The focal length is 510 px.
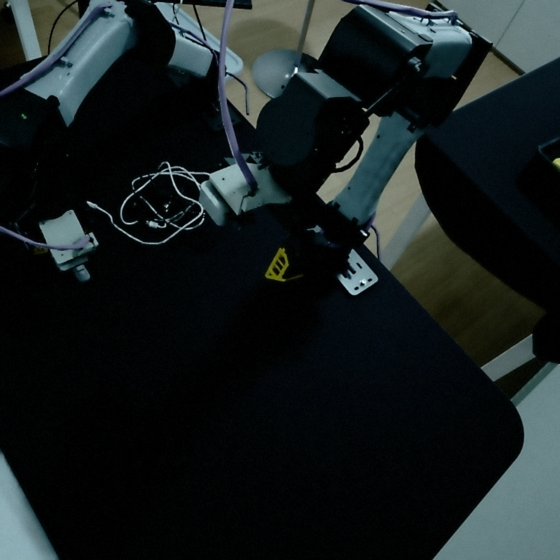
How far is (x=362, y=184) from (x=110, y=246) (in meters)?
0.453

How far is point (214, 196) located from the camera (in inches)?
19.27

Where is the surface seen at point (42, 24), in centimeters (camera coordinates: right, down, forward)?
(-103.9, -111.8, 221.1)

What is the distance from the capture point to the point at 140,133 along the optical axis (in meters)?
1.042

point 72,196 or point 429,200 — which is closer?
point 72,196

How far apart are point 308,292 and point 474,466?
1.312 feet

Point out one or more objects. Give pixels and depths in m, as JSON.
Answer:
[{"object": "black cable", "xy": [195, 208], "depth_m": 0.926}, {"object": "white cable", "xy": [91, 205], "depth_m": 0.917}]

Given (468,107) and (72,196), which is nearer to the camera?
(72,196)

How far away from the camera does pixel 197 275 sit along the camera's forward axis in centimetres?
90.2

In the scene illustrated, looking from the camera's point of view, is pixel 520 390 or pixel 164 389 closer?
pixel 164 389

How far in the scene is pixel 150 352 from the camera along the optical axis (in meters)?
0.817

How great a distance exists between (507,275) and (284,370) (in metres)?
0.656

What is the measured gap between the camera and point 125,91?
1093 millimetres

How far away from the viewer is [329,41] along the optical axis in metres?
0.461

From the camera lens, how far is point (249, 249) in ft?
3.115

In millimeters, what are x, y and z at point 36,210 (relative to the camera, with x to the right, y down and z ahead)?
(-346, -99, 719)

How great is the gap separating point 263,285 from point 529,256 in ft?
2.032

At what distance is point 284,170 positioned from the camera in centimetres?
51.3
